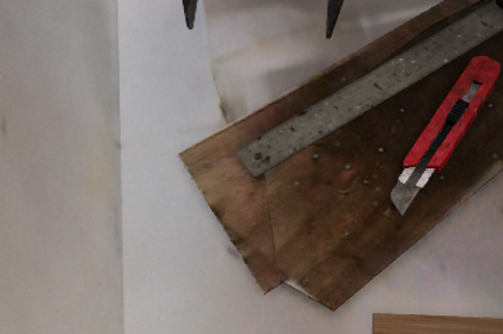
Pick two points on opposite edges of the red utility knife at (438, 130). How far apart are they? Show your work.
Physical span ≈ 2.9 cm
Endpoints: (428, 124), (457, 143)
Apparent span = √((457 - 428)² + (143 - 124)²) = 35 px
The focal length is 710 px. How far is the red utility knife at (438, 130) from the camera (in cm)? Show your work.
Distance = focal length × physical span / apparent span = 710 × 2.9 / 35 = 58.8 cm
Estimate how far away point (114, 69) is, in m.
0.639
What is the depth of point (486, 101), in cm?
59.3
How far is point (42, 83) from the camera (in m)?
0.457
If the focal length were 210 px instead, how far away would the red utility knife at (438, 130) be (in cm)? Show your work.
Distance = focal length × physical span / apparent span = 210 × 2.9 / 35 = 17.4 cm
